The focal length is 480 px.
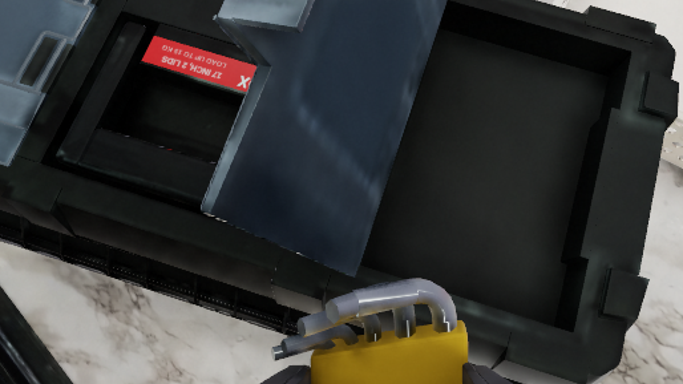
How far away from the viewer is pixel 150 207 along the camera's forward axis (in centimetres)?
21.9

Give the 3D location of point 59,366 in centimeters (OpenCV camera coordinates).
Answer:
(-22.6, 14.1, 43.1)

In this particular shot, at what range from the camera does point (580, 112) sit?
9.14 inches

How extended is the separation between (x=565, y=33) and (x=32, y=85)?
0.811 feet

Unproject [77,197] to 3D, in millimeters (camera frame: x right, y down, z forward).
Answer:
(-111, 2, 223)

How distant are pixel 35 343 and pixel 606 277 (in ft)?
1.462

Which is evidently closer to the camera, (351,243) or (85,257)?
(351,243)

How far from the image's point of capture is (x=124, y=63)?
236mm

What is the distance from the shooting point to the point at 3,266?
44.1 centimetres

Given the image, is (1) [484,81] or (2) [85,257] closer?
(1) [484,81]

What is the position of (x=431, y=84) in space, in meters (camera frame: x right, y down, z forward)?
(0.047, -0.056, 0.245)

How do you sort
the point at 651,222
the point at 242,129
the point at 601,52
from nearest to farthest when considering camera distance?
1. the point at 242,129
2. the point at 601,52
3. the point at 651,222

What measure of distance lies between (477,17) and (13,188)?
0.733 feet

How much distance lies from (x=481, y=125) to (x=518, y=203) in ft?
0.144

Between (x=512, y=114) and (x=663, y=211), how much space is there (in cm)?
25.1

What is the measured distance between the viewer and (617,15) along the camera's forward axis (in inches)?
8.47

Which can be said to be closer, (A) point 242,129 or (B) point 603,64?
(A) point 242,129

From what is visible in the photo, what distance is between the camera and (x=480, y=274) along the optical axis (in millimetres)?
220

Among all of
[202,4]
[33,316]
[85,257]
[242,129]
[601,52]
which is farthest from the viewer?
[33,316]

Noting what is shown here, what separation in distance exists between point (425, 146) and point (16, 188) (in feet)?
0.595

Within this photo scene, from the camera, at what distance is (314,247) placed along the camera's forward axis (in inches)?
6.30

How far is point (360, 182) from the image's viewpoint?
0.183m

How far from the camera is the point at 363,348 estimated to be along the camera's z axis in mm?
102
